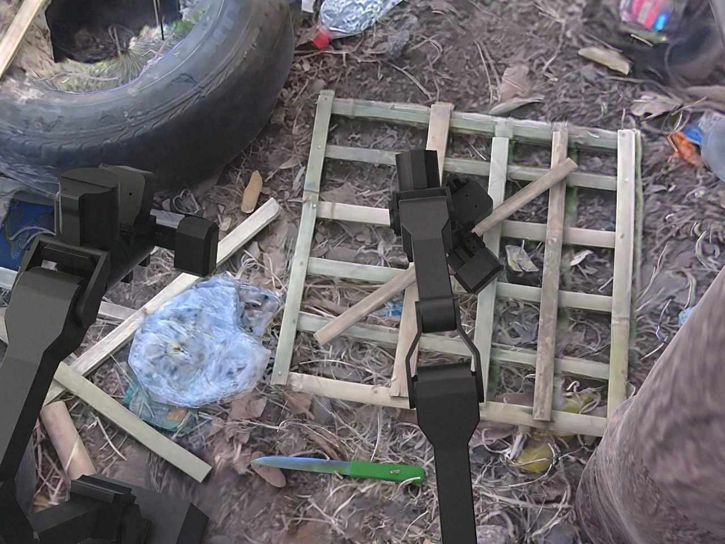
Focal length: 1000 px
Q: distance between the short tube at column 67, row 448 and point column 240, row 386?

They're about 0.26 m apart.

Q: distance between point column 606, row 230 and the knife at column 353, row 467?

They're about 0.53 m apart.

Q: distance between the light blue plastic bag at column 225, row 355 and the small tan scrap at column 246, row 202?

They're about 0.26 m apart.

